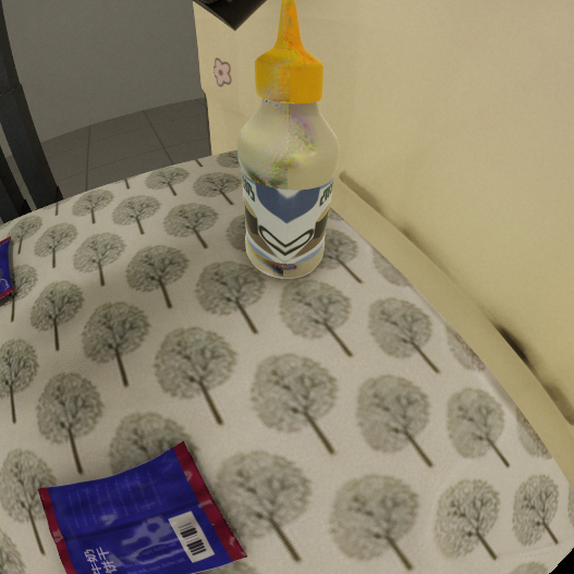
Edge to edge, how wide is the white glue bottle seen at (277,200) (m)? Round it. approx. 0.05 metres
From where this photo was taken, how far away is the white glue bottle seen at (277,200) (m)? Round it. approx. 0.17 metres
